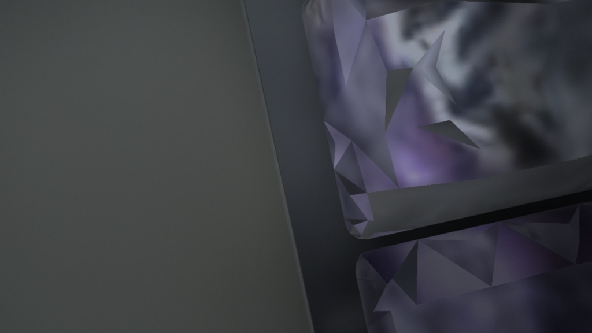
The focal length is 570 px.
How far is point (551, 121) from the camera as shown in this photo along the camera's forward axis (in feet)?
1.267

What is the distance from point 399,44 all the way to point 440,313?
0.634 feet

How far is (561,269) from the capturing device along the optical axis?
41.7cm

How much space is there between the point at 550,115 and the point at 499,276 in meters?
0.120

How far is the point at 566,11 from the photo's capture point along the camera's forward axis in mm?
383

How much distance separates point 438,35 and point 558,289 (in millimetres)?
199

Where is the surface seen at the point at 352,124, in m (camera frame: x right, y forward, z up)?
(0.042, 0.419, 0.031)

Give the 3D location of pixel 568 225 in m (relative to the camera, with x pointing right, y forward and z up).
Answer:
(0.198, 0.417, -0.043)

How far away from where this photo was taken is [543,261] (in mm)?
423

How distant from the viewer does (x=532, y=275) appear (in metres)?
0.414

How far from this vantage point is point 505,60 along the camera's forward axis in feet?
1.294

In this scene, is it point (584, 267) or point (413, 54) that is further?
point (584, 267)

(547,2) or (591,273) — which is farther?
(591,273)

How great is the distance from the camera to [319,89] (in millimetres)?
443

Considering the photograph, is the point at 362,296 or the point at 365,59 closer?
the point at 365,59

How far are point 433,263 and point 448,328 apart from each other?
0.050 metres

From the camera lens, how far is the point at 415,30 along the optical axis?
1.274 ft

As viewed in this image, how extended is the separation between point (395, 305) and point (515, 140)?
0.473ft

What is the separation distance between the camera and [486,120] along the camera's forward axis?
1.258 ft

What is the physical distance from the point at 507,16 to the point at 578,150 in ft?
0.339

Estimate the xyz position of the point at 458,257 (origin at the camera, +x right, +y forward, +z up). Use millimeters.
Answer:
(122, 430, -68)
